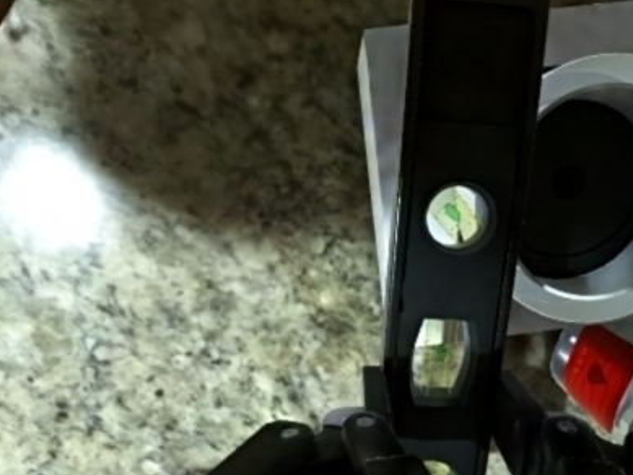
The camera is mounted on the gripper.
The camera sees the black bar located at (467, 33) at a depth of fourteen centimetres.
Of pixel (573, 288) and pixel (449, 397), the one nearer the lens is pixel (449, 397).
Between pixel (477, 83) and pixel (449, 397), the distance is ten centimetres.
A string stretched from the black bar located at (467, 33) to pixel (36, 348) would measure twenty-nine centimetres.
